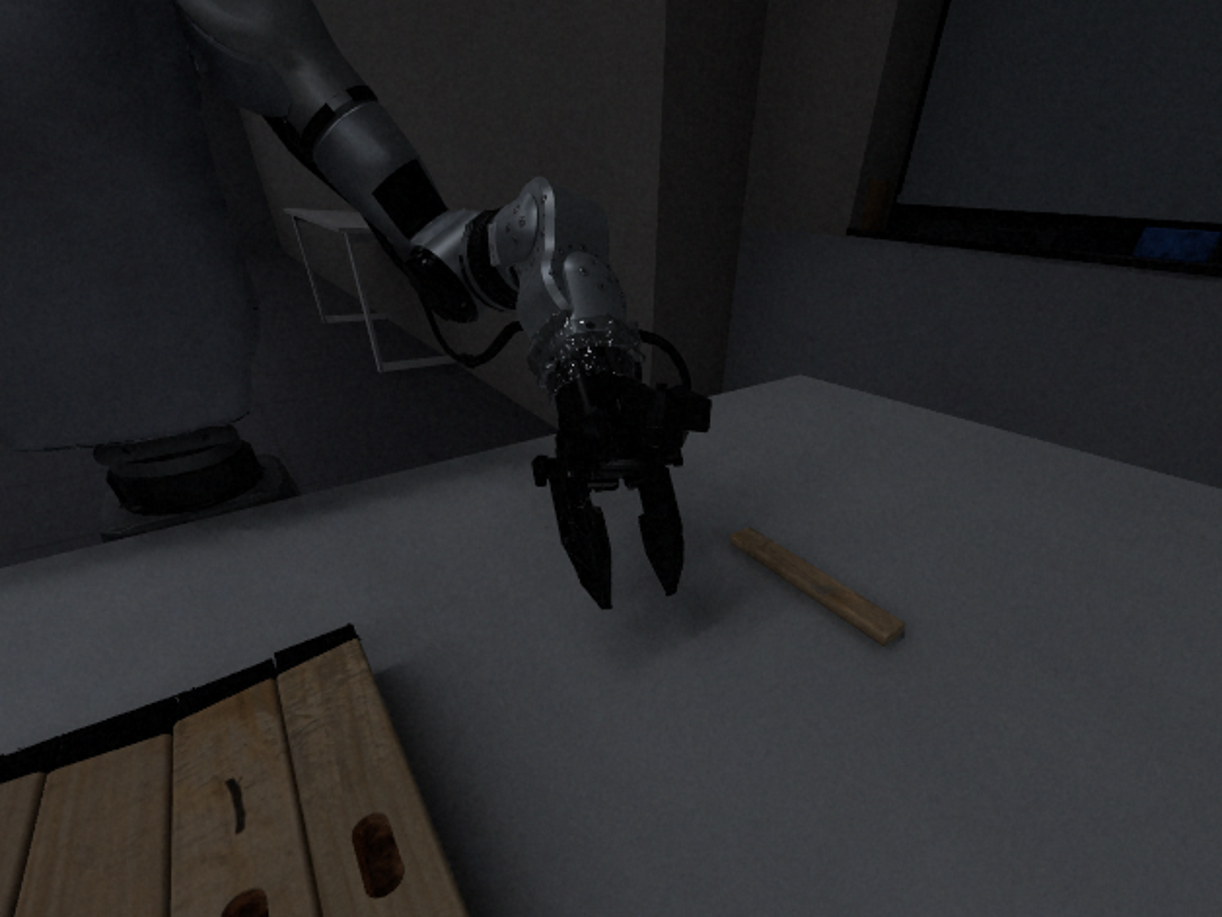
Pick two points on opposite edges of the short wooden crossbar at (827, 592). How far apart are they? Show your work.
Actual size ≈ 13.9 cm
Endpoints: (733, 533), (897, 636)
Size in pixels = √((897 − 733)² + (636 − 533)²) = 194 px
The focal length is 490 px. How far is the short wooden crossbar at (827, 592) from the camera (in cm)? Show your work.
Depth = focal length × actual size / size in pixels = 490 × 13.9 / 194 = 35.1 cm
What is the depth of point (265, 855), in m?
0.16
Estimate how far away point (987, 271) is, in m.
1.31
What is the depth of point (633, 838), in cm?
20.7
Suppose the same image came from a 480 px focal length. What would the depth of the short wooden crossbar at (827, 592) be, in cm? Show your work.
Depth = focal length × actual size / size in pixels = 480 × 13.9 / 194 = 34.4 cm
